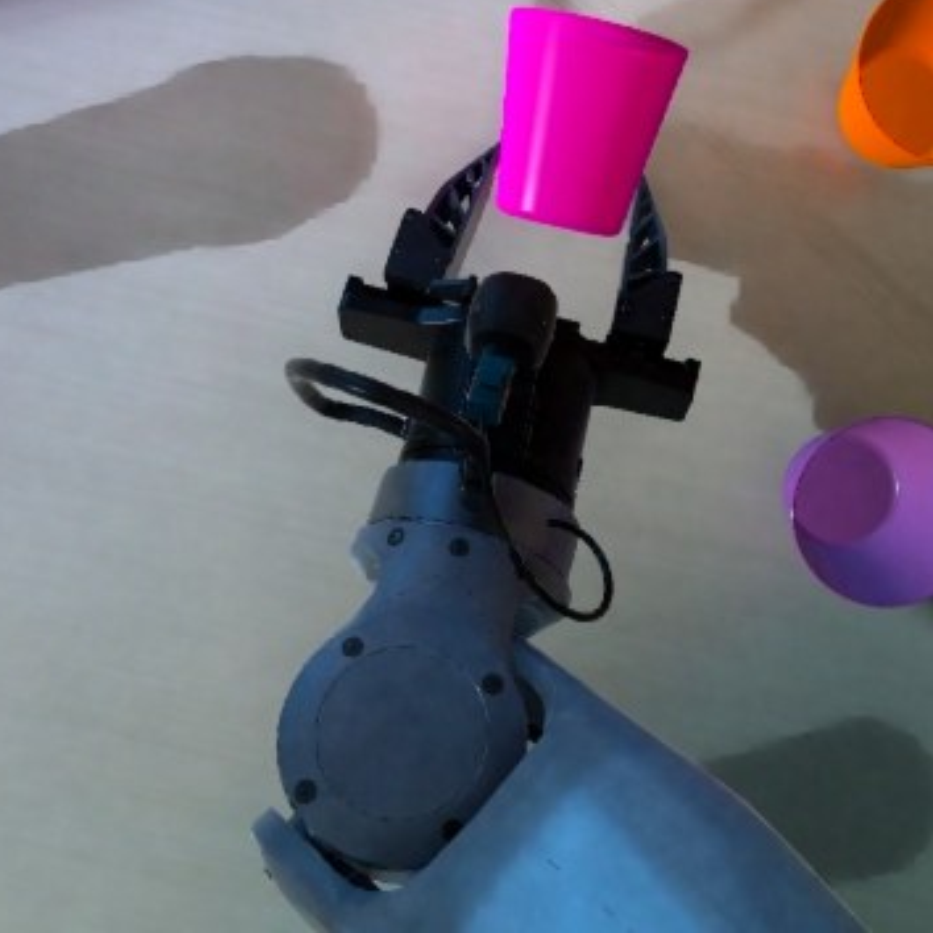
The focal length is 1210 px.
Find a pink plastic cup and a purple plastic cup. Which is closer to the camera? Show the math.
Pink plastic cup: pixel (578, 67), depth ≈ 47.2 cm
Purple plastic cup: pixel (913, 502), depth ≈ 54.3 cm
Compare the depths: 47.2 < 54.3
Closer to the camera: pink plastic cup
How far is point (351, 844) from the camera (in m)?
0.351
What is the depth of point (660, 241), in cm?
49.2
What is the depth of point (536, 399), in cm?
43.0
